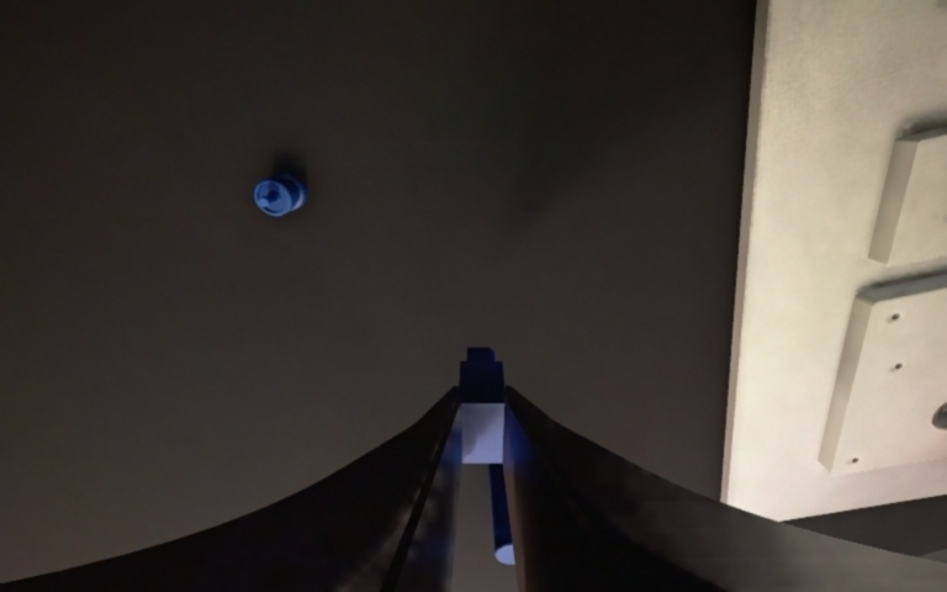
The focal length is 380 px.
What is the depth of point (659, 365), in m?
0.194
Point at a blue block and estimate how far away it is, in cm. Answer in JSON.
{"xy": [483, 374], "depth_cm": 10.0}
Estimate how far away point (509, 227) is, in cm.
16.1
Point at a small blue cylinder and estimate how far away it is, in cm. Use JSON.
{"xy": [291, 191], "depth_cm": 14.0}
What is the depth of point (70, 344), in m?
0.178
